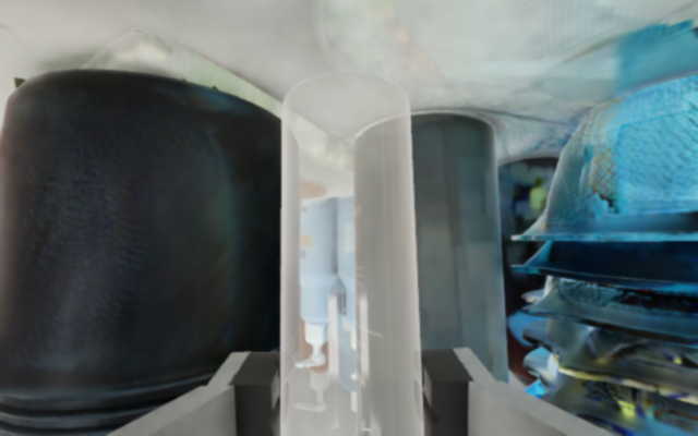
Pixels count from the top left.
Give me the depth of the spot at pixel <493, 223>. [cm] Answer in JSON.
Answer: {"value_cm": 14.8}
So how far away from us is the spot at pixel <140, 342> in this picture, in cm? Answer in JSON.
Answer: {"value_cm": 8.6}
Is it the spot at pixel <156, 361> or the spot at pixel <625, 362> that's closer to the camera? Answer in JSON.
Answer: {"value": "spot at pixel <156, 361>"}
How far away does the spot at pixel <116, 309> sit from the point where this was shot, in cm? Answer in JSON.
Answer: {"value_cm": 8.5}
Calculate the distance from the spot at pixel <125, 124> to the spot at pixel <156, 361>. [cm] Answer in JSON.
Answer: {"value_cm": 7.1}
